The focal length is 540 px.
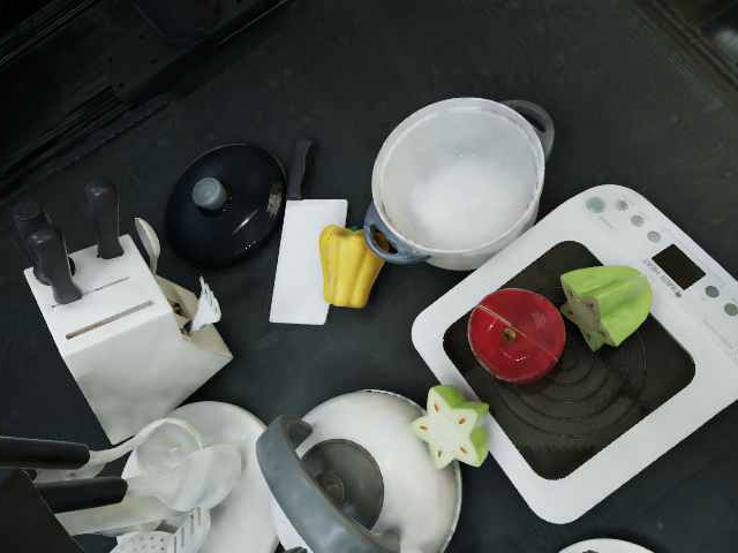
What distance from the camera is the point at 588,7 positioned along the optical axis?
1.424 feet

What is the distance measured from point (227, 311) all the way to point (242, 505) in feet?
0.492

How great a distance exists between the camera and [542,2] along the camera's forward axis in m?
0.449

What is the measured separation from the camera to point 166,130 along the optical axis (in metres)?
0.538

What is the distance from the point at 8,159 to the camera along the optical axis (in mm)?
572

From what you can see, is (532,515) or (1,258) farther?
(1,258)

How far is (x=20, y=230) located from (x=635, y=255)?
1.179ft

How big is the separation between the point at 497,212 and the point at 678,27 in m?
0.202

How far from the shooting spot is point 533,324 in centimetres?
28.7

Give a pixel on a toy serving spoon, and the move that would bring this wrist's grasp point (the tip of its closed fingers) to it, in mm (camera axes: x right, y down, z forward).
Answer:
(209, 487), offset (-124, 60, 215)

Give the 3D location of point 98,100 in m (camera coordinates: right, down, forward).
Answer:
(-0.269, -0.175, 0.558)

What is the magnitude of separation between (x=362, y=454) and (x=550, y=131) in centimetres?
24.0

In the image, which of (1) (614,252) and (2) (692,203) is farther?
(2) (692,203)

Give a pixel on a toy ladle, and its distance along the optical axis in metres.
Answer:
[162,440], 0.385 metres

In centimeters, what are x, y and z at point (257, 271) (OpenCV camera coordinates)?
(-9.2, -0.4, 45.6)

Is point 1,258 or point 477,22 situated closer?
point 477,22

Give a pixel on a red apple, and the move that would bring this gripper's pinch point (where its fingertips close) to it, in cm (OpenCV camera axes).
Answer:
(509, 303), offset (5.7, -6.3, 14.8)

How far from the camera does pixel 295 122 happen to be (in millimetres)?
491

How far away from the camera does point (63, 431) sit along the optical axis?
467 mm

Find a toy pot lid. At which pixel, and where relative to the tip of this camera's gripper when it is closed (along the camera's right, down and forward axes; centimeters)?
(215,210), offset (-14.9, -13.4, 32.0)

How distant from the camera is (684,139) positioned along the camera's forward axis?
0.377m

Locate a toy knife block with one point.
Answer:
(137, 378)

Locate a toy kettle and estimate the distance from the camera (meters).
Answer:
(423, 524), 0.307 meters
